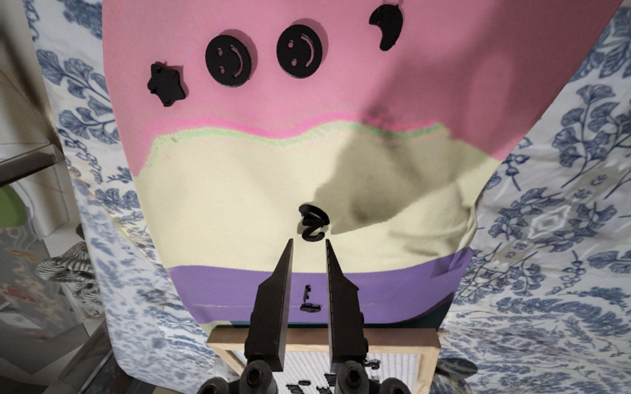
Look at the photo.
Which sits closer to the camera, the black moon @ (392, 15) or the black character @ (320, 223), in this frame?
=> black moon
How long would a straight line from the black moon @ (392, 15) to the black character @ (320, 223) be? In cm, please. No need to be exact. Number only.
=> 10
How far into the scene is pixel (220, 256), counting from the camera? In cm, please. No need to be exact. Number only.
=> 16
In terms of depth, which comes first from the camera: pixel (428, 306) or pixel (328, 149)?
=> pixel (328, 149)
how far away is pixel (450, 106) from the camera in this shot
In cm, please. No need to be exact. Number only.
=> 11
